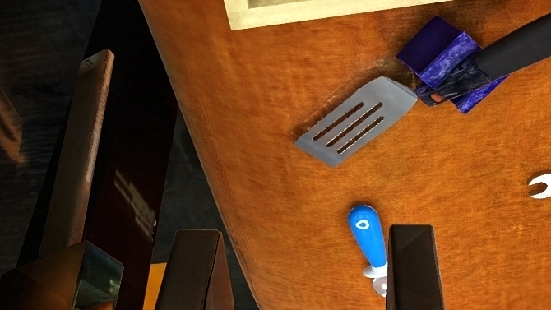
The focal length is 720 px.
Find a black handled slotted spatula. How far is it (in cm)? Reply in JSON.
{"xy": [469, 70], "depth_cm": 42.2}
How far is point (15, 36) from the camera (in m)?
0.953
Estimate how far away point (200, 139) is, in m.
0.575
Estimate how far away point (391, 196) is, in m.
0.572
